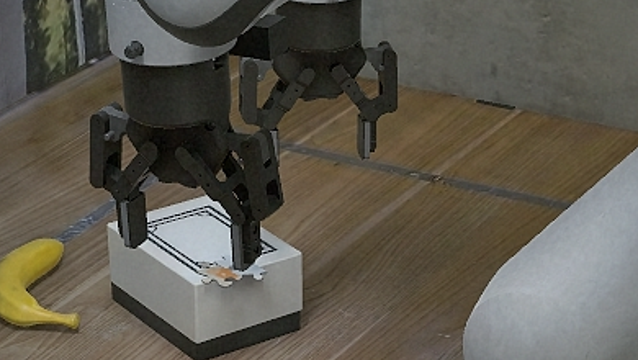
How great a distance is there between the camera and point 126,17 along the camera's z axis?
4.981 feet

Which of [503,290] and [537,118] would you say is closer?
[503,290]

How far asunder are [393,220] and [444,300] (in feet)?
0.616

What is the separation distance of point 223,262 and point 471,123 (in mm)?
594

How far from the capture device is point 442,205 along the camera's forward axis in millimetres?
2385

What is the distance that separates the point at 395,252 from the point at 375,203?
0.393 ft

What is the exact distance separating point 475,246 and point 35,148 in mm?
540

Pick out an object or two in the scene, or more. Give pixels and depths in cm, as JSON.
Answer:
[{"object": "black box", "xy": [198, 352], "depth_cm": 206.7}, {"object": "yellow banana", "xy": [17, 274], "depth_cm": 217.5}]

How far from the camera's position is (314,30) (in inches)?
76.50

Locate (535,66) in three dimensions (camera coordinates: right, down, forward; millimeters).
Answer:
(249, -131, 2603)

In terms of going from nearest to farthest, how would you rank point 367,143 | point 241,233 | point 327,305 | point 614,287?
point 614,287, point 241,233, point 367,143, point 327,305

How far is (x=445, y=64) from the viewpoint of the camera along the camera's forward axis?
2665 mm

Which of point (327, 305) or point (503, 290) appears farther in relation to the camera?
point (327, 305)

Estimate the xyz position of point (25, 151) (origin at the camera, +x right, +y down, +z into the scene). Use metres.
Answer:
(-0.326, -0.032, 2.522)

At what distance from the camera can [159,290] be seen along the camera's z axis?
209.7cm

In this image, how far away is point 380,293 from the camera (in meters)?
2.199

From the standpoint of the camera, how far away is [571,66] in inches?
101.54

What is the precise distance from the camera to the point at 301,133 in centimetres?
256.5
